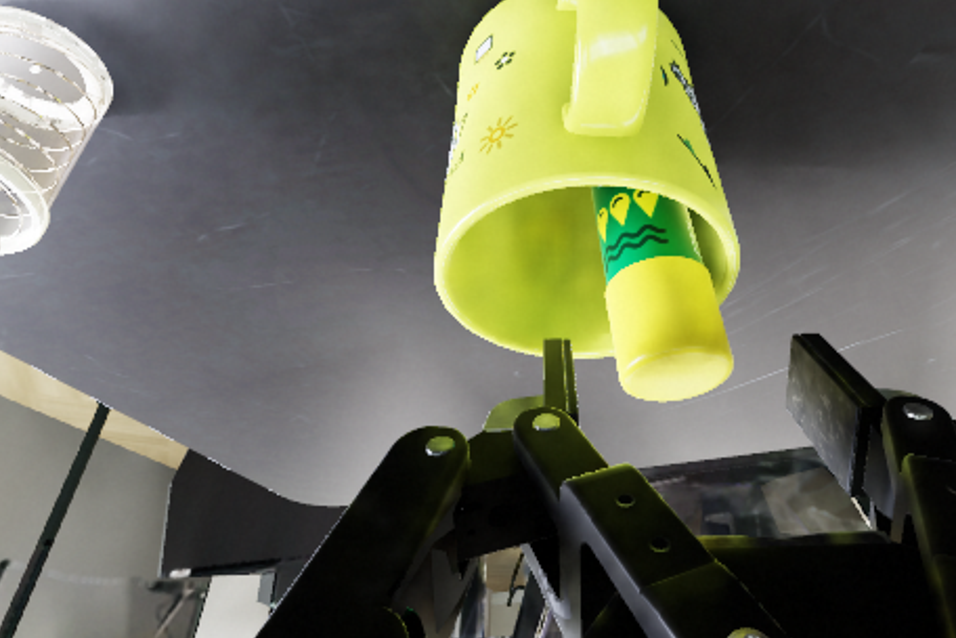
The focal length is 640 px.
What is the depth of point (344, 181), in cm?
28.1
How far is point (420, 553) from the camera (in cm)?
8.9
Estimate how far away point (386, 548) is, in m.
0.087
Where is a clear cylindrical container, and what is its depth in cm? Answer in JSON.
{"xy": [9, 114], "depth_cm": 19.2}
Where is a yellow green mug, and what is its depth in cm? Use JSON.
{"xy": [560, 59], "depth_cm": 18.0}
